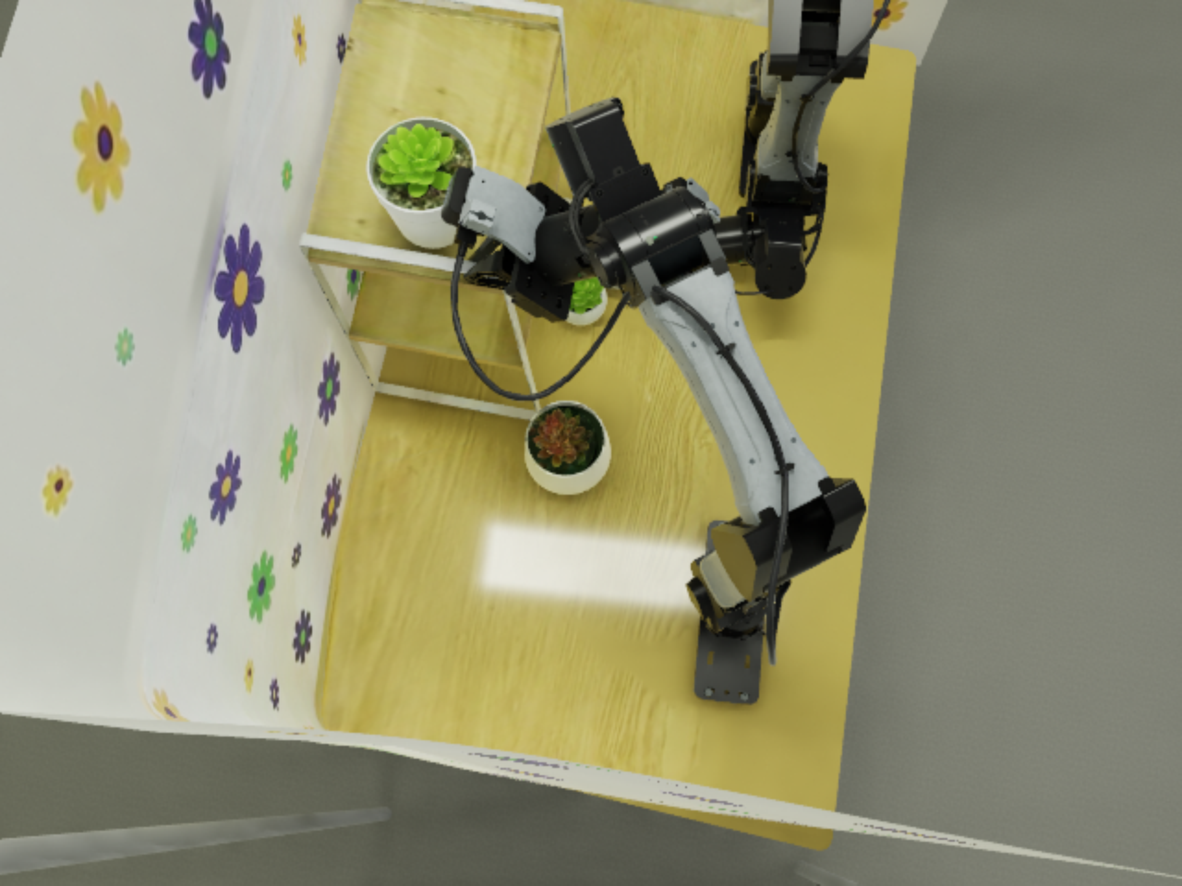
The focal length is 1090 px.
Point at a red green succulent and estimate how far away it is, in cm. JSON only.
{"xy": [569, 454], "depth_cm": 120.3}
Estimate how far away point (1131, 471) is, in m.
2.013
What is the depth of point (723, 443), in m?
0.786
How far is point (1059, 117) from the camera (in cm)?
224.3
